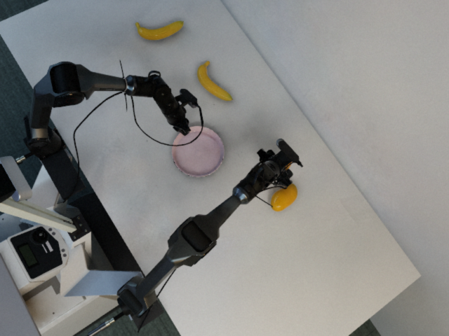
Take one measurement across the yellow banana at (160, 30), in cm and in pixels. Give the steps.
Actual size ~ 15.7 cm
Edge pixels: (137, 31), (179, 30)
Size in pixels = sqrt((179 - 137)**2 + (31 - 30)**2) = 42 px
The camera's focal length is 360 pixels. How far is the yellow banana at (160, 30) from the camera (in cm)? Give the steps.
Depth = focal length * actual size / size in pixels = 360 * 15.7 / 42 = 134.6 cm
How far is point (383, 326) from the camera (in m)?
1.81
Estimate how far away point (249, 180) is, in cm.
94.7
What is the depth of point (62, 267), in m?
1.15
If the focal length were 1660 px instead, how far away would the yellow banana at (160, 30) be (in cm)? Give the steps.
Depth = focal length * actual size / size in pixels = 1660 * 15.7 / 42 = 620.5 cm
